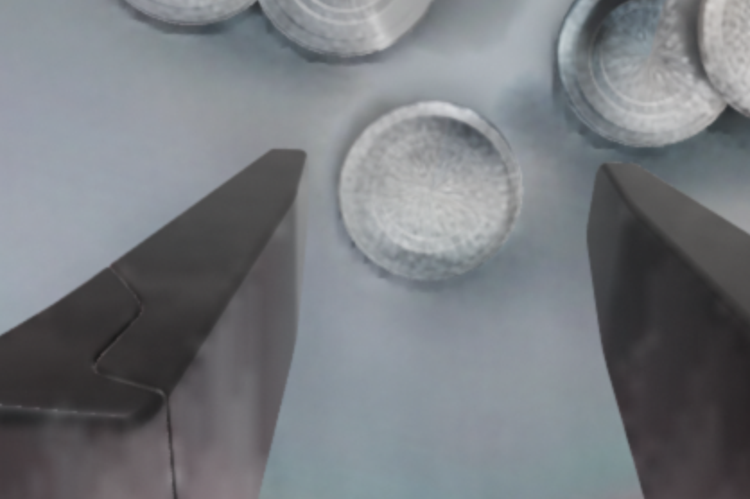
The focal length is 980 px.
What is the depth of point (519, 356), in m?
0.139
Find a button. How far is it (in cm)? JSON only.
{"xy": [449, 191], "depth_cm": 13.3}
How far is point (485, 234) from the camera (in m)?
0.132
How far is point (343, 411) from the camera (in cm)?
14.0
